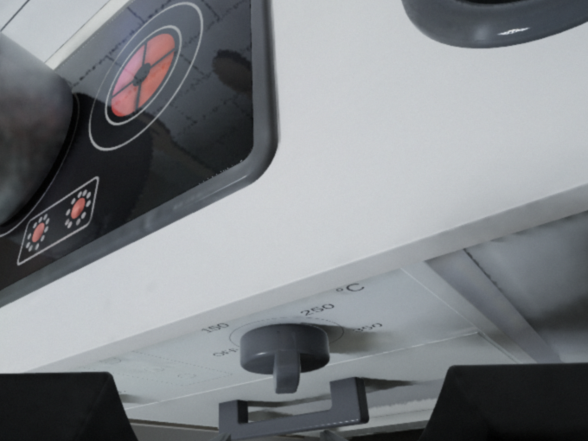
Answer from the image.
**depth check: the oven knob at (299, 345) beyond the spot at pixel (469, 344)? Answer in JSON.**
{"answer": false}

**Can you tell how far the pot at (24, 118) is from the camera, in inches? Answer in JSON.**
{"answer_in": 9.3}

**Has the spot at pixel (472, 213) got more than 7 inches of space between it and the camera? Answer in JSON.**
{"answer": false}

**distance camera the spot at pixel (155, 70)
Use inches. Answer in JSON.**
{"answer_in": 9.0}

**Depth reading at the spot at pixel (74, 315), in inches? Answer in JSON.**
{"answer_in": 7.5}

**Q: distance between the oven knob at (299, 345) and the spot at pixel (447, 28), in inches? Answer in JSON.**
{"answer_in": 4.8}

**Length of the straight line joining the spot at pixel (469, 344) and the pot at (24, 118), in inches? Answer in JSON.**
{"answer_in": 10.3}

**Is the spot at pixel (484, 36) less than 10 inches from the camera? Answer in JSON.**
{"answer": true}

